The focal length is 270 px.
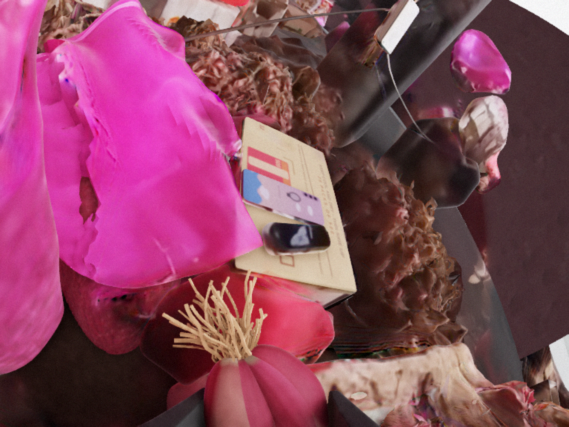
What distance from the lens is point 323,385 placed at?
18.4 cm

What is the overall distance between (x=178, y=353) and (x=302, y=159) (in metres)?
0.48

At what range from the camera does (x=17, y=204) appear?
0.302 ft

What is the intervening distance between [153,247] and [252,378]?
0.892 feet

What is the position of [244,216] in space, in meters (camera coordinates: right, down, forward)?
(-0.055, 0.004, 0.373)

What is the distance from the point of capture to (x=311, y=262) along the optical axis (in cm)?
43.3

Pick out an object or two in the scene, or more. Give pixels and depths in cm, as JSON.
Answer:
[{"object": "white rectangular box", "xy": [401, 12], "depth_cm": 55.7}]

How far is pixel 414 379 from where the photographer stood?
0.746ft

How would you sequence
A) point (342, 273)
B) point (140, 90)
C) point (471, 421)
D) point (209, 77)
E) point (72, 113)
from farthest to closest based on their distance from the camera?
point (209, 77)
point (342, 273)
point (140, 90)
point (72, 113)
point (471, 421)

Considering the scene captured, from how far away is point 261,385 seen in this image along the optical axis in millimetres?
68

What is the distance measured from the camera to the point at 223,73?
0.63 meters

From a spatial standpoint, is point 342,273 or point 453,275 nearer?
point 342,273

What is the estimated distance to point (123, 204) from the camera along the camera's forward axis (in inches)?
12.24

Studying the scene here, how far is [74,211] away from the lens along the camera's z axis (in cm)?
25.2

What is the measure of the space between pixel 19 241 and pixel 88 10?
0.67 meters

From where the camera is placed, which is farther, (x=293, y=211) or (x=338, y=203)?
(x=338, y=203)

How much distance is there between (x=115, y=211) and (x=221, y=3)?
1200 millimetres

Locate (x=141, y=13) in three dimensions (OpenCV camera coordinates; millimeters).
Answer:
(-221, -307, 299)
